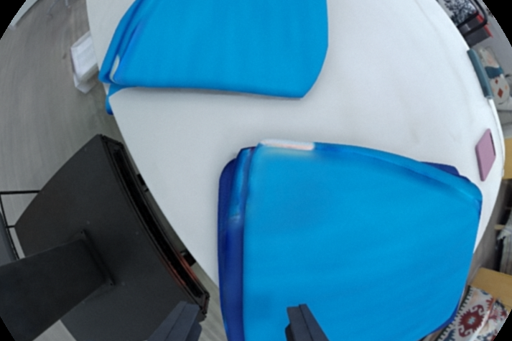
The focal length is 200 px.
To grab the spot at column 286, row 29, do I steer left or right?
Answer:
Right, as far as I can tell.
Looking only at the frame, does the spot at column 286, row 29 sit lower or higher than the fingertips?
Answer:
In the frame, the spot at column 286, row 29 appears higher than the fingertips.
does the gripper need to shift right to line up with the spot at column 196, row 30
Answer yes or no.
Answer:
No.
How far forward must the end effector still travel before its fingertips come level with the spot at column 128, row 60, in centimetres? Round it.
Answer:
The spot at column 128, row 60 is 2 centimetres ahead.
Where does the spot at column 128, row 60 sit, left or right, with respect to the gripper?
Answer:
It's left for the spot at column 128, row 60.
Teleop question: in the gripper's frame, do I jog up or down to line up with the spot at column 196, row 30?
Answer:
It's up in the gripper's frame.
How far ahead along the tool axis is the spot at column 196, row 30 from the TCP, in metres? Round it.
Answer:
Something like 0.03 metres.
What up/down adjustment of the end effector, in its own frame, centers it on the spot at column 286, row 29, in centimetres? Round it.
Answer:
Move 23 centimetres up.
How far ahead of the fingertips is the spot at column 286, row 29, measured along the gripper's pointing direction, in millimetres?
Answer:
Around 38 millimetres forward.
